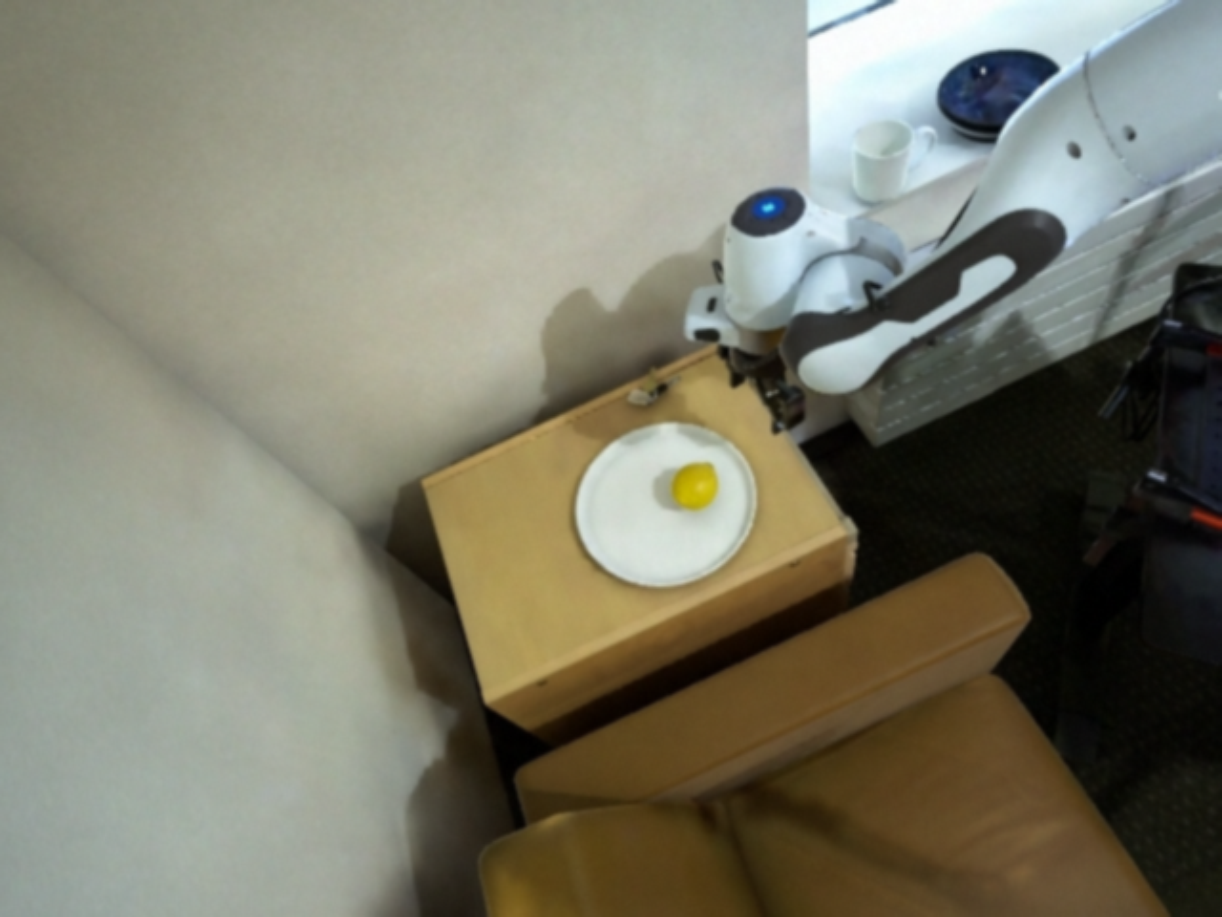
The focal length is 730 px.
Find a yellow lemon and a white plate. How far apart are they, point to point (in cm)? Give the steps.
Yellow lemon: pixel (692, 488), depth ≈ 100.9 cm
White plate: pixel (667, 539), depth ≈ 104.4 cm
Offset across the image ≈ 8.1 cm
Depth offset = 104.4 - 100.9 = 3.5 cm
Distance = sqrt(offset across the image^2 + depth offset^2) = sqrt(8.1^2 + 3.5^2) = 8.8 cm
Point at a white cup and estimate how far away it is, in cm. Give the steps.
Position in the image: (888, 169)
Opposite edges: (894, 120), (894, 196)
Size in pixels = 196 - 120 = 76 px
True size ≈ 11.6 cm
Distance = focal length * true size / size in pixels = 730 * 11.6 / 76 = 111.4 cm
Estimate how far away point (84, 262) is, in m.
0.84
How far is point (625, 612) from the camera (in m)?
1.01
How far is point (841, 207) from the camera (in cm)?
124.3
